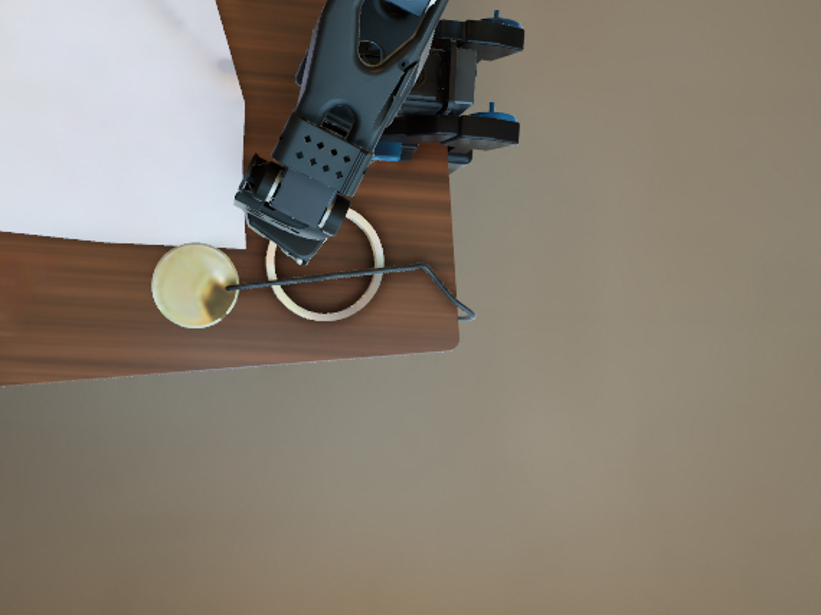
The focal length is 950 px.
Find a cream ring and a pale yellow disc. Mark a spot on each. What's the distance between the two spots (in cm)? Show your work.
Cream ring: at (327, 317), depth ~ 73.2 cm
Pale yellow disc: at (205, 280), depth ~ 72.3 cm
Gap in the image plane ~ 9.8 cm
Depth gap = 73.2 - 72.3 = 0.9 cm
Distance = sqrt(gap in the image plane**2 + depth gap**2) = sqrt(9.8**2 + 0.9**2) = 9.8 cm
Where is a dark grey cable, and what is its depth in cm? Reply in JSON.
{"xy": [406, 268], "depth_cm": 74.0}
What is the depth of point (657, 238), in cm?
158.9
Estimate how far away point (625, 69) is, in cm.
158.3
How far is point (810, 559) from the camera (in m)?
1.627
